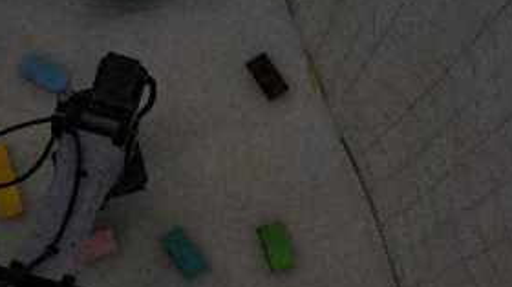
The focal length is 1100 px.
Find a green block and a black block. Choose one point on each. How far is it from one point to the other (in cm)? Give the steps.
Green block: at (280, 253), depth ~ 143.1 cm
Black block: at (266, 75), depth ~ 151.2 cm
Offset across the image ~ 23.0 cm
Depth offset = 151.2 - 143.1 = 8.1 cm
Straight-line distance = sqrt(offset across the image**2 + depth offset**2) = sqrt(23.0**2 + 8.1**2) = 24.4 cm
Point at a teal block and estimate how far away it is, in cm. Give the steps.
Position in the image: (194, 265)
Edge pixels: (169, 234), (198, 272)
Size in pixels = sqrt((198 - 169)**2 + (272 - 234)**2) = 48 px
Real size ~ 6.1 cm
Distance = focal length * real size / size in pixels = 1100 * 6.1 / 48 = 139.8 cm
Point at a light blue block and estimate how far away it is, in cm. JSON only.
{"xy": [50, 75], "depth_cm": 147.8}
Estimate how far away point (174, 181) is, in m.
1.461
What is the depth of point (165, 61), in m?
1.517
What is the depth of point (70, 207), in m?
1.018
